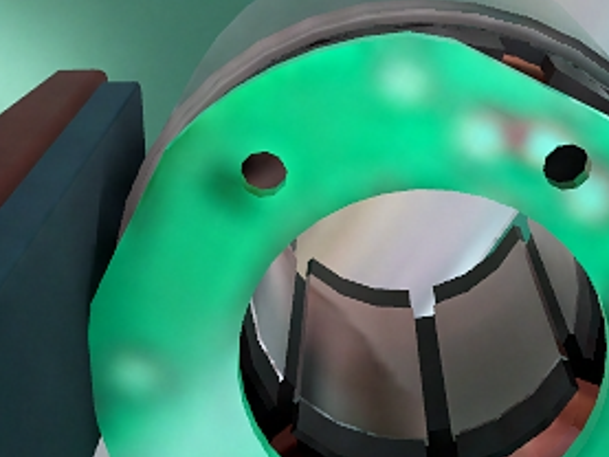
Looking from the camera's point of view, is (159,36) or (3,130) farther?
(159,36)

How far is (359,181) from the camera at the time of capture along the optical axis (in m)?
0.079

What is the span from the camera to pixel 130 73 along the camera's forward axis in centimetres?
19.9

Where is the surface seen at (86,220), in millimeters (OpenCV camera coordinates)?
(-14, -1, 83)

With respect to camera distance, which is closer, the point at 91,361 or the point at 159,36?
the point at 91,361

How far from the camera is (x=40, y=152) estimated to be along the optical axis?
0.275 ft

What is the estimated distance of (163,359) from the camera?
0.276ft

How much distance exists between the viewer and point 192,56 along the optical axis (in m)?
0.198

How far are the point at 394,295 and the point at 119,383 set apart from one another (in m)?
0.046

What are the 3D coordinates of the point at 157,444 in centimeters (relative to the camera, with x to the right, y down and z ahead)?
(-1.0, 1.4, 8.6)

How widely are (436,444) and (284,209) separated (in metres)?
0.030

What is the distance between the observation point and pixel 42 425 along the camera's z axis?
0.072 m

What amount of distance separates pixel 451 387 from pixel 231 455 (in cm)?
2.6

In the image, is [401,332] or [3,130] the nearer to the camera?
[3,130]

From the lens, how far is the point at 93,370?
84mm

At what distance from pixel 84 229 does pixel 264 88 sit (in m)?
0.015

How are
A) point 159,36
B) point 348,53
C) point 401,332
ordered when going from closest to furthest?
point 348,53 → point 401,332 → point 159,36

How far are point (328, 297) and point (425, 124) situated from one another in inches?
1.72

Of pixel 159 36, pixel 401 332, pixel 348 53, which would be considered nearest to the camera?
pixel 348 53

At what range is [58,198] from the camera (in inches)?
2.98

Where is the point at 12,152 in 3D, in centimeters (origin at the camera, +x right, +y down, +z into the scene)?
(-1.9, -0.5, 8.2)

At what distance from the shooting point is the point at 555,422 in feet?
0.308
